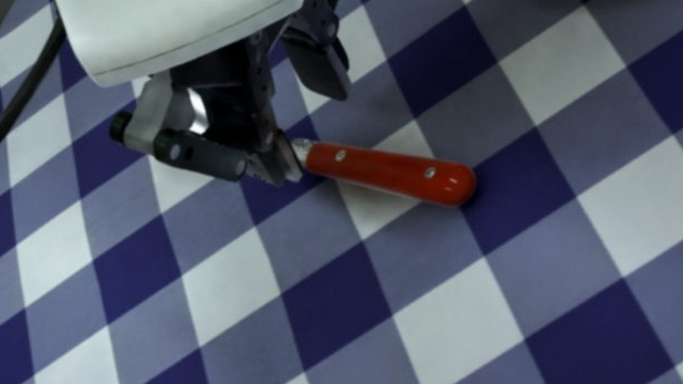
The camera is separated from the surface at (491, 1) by six hundred thirty-four millimetres.
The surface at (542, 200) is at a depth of five hundred fifty-three millimetres.
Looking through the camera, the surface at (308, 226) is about six hundred sixteen millimetres away.
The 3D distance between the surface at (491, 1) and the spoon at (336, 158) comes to ninety-six millimetres.
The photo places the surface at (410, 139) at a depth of six hundred twelve millimetres.
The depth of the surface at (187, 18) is four hundred one millimetres.
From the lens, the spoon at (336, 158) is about six hundred twelve millimetres away.
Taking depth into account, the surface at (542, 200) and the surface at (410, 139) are seventy-eight millimetres apart.
